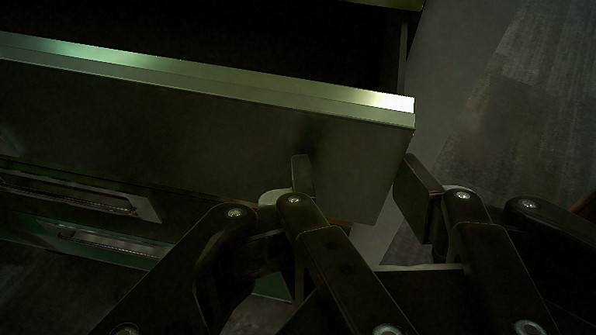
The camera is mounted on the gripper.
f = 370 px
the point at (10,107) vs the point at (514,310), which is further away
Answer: the point at (10,107)
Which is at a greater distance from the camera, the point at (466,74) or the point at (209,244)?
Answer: the point at (466,74)
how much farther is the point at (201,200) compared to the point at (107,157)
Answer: 0.171 metres
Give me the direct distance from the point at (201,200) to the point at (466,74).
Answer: 0.261 metres
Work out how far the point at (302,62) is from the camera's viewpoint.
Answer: 0.266 metres
